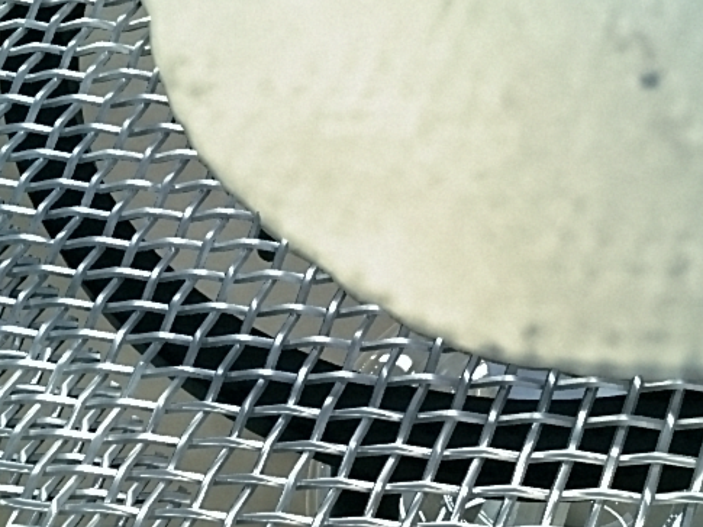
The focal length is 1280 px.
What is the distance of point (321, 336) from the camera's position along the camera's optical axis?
0.084 meters

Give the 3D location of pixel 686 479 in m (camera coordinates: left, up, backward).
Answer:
(-0.021, -0.014, -0.082)

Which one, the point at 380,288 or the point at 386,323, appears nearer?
the point at 380,288

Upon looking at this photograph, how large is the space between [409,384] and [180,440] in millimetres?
15

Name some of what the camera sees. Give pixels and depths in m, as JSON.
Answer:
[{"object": "wire gauze", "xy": [580, 183], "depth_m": 0.088}]

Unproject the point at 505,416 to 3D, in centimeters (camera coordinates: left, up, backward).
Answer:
(-1.0, -1.0, -8.1)

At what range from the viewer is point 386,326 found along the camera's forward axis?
0.269m

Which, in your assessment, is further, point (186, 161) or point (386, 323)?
point (386, 323)

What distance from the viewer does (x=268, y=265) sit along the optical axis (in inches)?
10.96

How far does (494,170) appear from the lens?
0.089m

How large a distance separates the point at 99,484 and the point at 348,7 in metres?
0.041

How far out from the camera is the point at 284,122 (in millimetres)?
93

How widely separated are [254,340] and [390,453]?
1.2cm

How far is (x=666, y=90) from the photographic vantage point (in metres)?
0.091

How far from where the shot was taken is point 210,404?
82 millimetres

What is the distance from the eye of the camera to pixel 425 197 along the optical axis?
0.088 meters

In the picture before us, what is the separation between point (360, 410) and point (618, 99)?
1.16 inches
